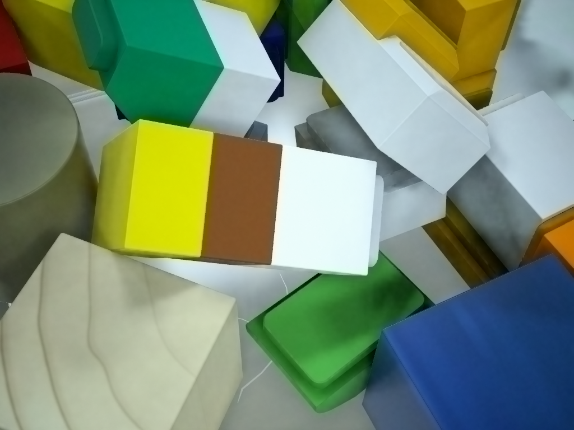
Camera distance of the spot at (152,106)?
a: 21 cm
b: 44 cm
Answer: a
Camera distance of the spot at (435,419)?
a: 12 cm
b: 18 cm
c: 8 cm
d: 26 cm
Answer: b
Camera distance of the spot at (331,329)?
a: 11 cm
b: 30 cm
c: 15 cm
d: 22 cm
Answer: d
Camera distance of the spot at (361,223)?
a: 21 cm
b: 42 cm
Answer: a
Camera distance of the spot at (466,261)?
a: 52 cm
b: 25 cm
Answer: b
